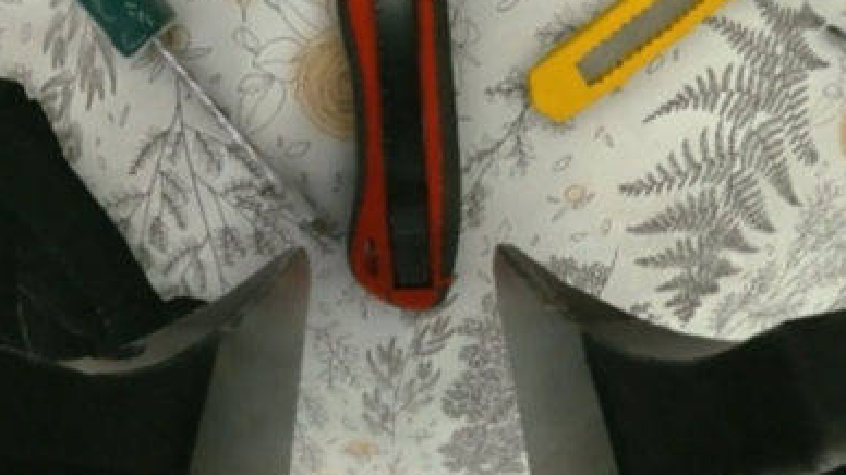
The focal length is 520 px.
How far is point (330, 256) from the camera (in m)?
0.207
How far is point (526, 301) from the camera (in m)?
0.111
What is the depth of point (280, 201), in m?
0.196
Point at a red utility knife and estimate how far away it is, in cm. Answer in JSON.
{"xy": [424, 208], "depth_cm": 18.4}
